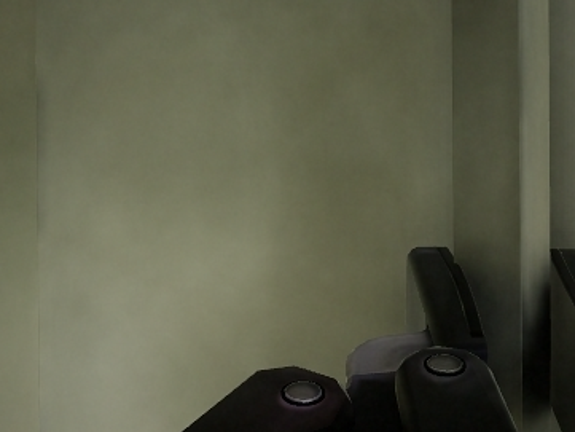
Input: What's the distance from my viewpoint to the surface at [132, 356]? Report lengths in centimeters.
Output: 24.5 centimeters
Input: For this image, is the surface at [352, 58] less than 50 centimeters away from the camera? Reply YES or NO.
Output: YES
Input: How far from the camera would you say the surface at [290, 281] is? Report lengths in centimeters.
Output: 21.7 centimeters
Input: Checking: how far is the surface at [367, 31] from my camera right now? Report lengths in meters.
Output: 0.203 meters
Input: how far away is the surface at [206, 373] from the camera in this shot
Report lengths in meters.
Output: 0.232 meters
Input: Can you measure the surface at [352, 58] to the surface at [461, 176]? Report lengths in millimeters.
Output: 57 millimeters
